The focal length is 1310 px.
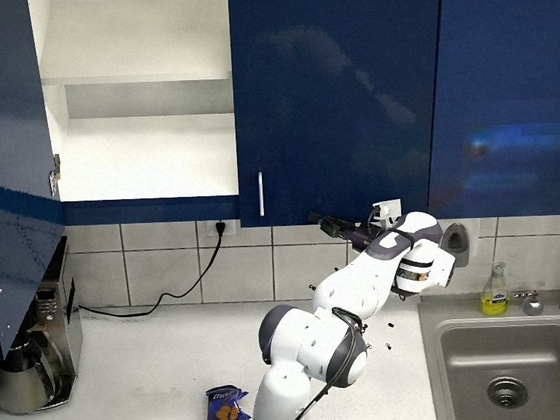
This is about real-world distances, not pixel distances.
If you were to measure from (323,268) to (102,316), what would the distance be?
2.058 feet

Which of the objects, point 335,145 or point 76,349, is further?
point 76,349

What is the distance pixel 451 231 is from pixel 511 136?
1.822 ft

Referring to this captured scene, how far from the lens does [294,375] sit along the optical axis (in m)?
2.45

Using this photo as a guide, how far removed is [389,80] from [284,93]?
0.23 metres

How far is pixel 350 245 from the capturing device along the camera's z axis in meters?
3.54

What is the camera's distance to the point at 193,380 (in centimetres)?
342.5

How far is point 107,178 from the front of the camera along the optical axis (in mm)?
3047

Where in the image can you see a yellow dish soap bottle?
(496, 292)

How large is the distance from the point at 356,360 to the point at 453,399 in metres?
1.13

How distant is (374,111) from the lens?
2826 millimetres

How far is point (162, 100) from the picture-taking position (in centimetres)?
321.6

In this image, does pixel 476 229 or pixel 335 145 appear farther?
pixel 476 229

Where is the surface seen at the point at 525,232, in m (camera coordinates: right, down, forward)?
(0.664, 0.062, 3.536)

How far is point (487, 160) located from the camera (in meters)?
2.92

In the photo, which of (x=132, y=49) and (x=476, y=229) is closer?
(x=132, y=49)

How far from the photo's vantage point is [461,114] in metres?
2.84

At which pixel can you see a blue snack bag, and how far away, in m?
[217, 403], 3.281 m

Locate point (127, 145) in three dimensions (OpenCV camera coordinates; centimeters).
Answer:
(-36.6, -15.5, 314.8)
